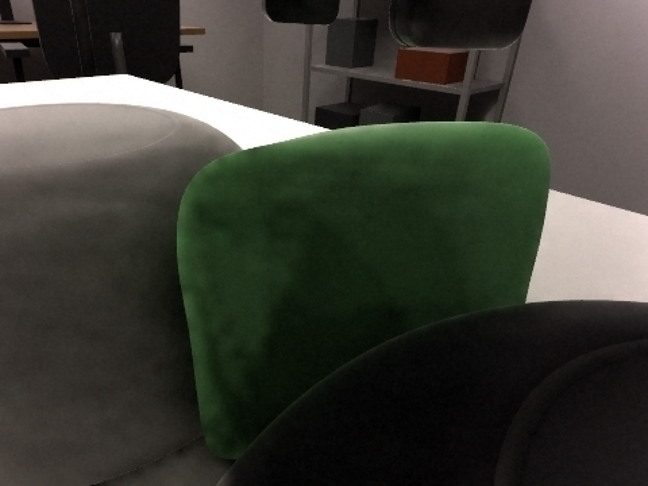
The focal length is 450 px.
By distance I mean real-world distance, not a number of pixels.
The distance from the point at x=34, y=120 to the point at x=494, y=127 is 150 mm.
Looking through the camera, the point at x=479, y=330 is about 68 mm away.
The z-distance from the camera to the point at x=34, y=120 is 152 mm.
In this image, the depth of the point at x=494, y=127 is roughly 119 mm.
